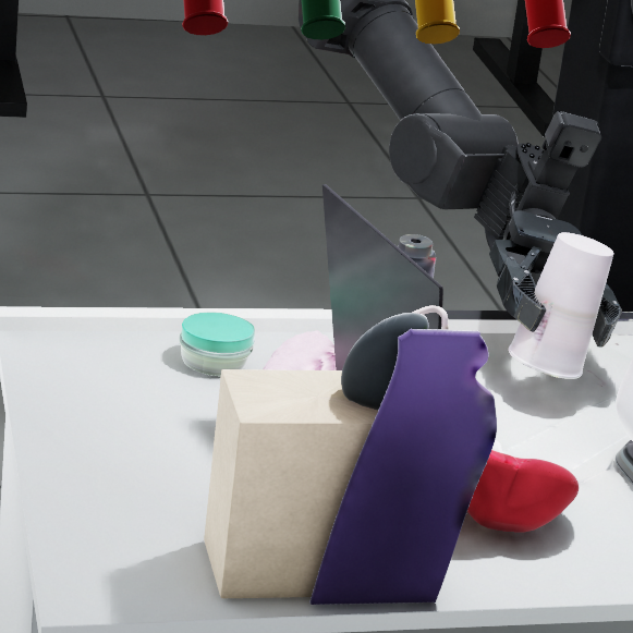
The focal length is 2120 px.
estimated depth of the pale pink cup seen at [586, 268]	6.3 ft
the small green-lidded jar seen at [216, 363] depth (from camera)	6.5 ft
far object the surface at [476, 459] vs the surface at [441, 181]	the surface at [441, 181]
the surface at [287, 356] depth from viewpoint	6.4 ft
